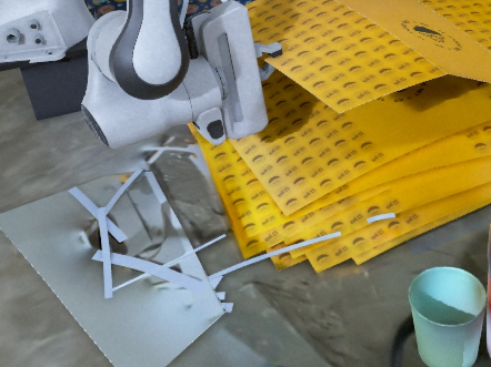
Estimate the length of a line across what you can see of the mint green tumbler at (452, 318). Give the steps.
True size ≈ 8.8 cm
Endpoints: (414, 326), (484, 313)
Apparent size = √((484 − 414)² + (326 − 313)²) = 71 px
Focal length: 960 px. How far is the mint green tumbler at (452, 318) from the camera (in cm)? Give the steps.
Distance = focal length × true size ÷ apparent size = 960 × 8.8 ÷ 71 = 119.0 cm
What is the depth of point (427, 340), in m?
1.16
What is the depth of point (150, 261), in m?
1.40
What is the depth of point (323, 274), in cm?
134.6
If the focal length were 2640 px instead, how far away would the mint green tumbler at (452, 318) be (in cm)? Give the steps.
Distance = focal length × true size ÷ apparent size = 2640 × 8.8 ÷ 71 = 327.2 cm
